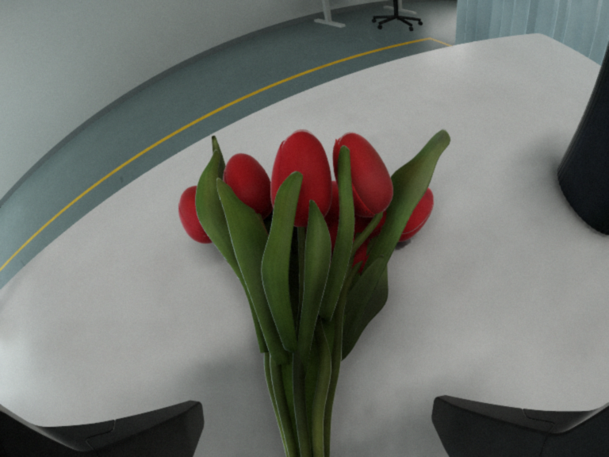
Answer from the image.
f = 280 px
Q: in the gripper's frame, how should the end effector translate to align with the red flowers in millimeters?
Answer: left 6 mm, up 60 mm
The surface at column 319, row 228: nearer than 100 mm to the end effector's fingertips?
Answer: yes
how much to nudge the hand left or right for the surface at column 170, row 270
[millimeters]
Answer: left 111 mm
Along the gripper frame's vertical axis, how far is the surface at column 553, row 122 from where the gripper points in millimeters?
Answer: up 212 mm
do i go right to grab the surface at column 553, row 122?
Answer: yes
How far is the surface at column 170, row 270 from the tool's pointing line, up or down, in the wrist camera image in millimeters?
Answer: up 49 mm
How far must the jaws travel forward to reach the level of the red flowers in millimeters?
Answer: roughly 49 mm
